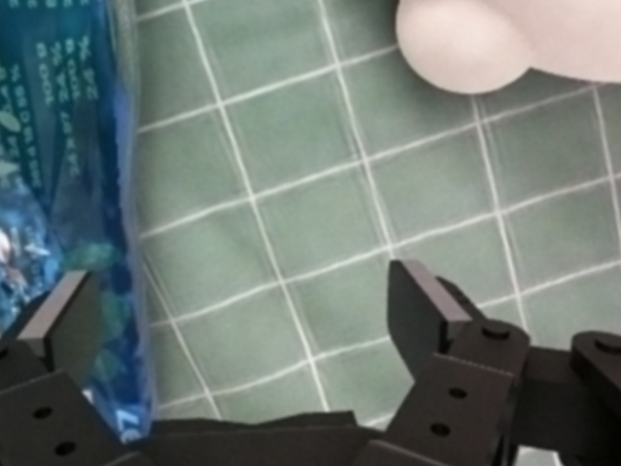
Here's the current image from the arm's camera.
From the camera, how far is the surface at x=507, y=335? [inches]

4.2 in

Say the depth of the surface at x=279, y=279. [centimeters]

23.2 cm

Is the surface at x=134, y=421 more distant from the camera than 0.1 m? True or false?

true

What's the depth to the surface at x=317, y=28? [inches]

8.0 in

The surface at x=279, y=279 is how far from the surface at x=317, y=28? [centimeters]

10.1 cm

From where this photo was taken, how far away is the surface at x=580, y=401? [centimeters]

10.5 cm

